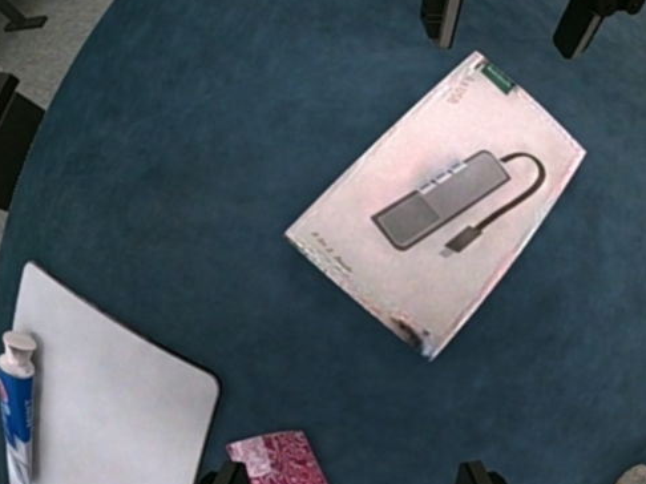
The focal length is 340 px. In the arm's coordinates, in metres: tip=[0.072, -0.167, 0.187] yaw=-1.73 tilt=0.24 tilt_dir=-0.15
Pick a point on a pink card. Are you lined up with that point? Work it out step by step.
Pink card: pixel (270, 471)
Spot straight below the gripper: (353, 402)
Offset right in the picture ≈ -0.055 m
Offset up in the picture ≈ -0.054 m
Picture right, in the arm's axes = (cos(yaw), sin(yaw)) = (cos(-1.73), sin(-1.73)) = (-0.159, -0.987)
Picture up, in the arm's axes = (-sin(yaw), cos(yaw)) = (0.987, -0.159)
Move = offset right × picture right + offset up × picture up = -0.055 × (-0.159, -0.987) + (-0.054) × (0.987, -0.159) = (-0.045, 0.063) m
Target = tip + move = (0.072, -0.167) + (-0.045, 0.063) = (0.027, -0.104) m
Length of the move = √((-0.045)² + 0.063²) = 0.077 m
Lined up (within 0.02 m)? 0.077 ≥ 0.02, so no
